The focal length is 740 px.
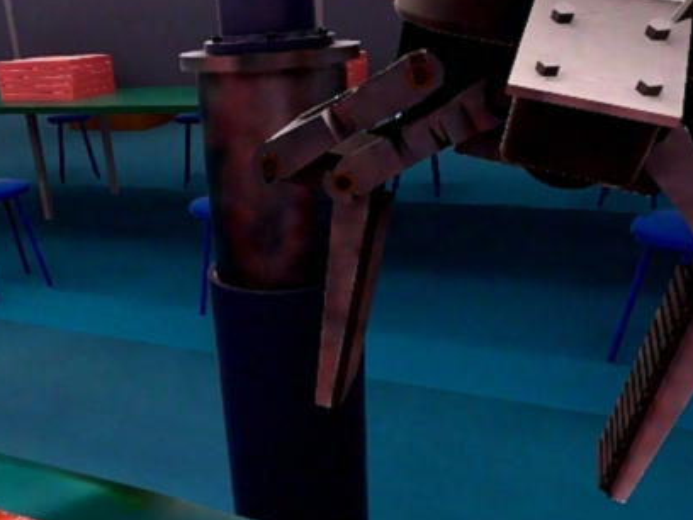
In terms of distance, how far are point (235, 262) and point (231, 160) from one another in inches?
4.33

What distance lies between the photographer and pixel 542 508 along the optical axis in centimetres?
166.3

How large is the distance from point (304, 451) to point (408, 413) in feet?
4.152

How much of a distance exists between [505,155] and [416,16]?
1.68 inches

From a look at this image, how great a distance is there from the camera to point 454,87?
0.174 m

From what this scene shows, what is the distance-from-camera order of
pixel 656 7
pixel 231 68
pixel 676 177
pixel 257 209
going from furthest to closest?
1. pixel 257 209
2. pixel 231 68
3. pixel 676 177
4. pixel 656 7

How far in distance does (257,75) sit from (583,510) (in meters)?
1.338

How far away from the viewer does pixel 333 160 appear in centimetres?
18.8

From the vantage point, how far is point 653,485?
1742 millimetres

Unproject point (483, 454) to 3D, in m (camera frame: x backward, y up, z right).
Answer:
(-1.868, -0.488, 0.340)

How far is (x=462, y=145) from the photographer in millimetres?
178

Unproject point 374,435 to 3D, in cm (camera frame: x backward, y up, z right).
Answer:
(-195.9, -46.7, 7.3)

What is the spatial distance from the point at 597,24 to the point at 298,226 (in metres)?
0.630

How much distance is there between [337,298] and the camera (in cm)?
20.4

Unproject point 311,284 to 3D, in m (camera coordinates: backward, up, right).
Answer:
(-0.787, -0.026, -0.038)

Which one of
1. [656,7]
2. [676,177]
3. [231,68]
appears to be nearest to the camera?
[656,7]

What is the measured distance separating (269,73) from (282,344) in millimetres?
278

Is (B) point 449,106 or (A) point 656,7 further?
(B) point 449,106

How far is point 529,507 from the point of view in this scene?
5.475 ft

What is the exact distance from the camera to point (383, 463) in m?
1.839

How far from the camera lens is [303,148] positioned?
18.4 cm
